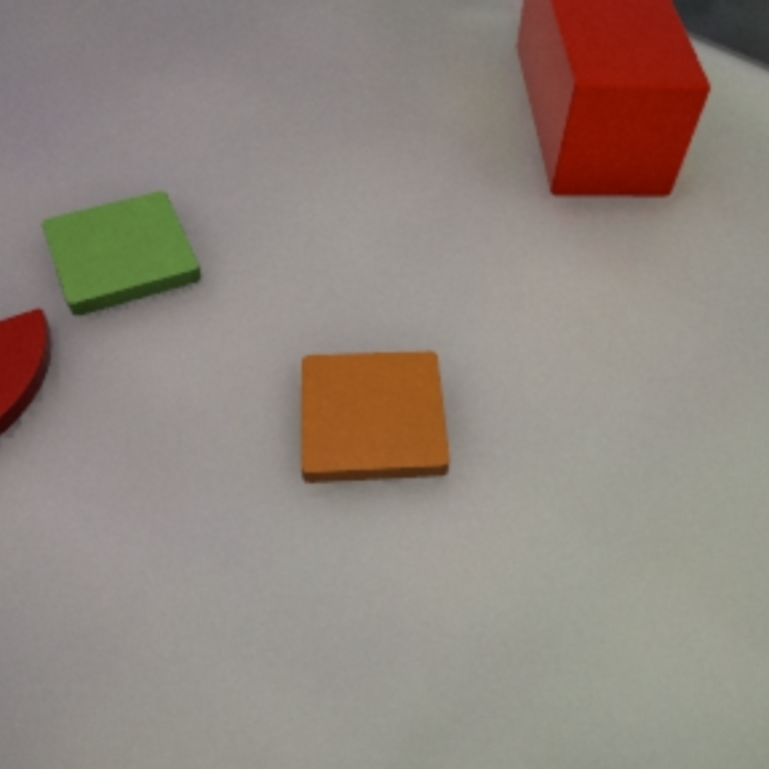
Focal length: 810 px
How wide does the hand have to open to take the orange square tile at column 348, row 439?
2.4 cm
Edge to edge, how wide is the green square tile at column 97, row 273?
2.5 cm
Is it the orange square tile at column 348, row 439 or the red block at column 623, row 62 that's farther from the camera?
the red block
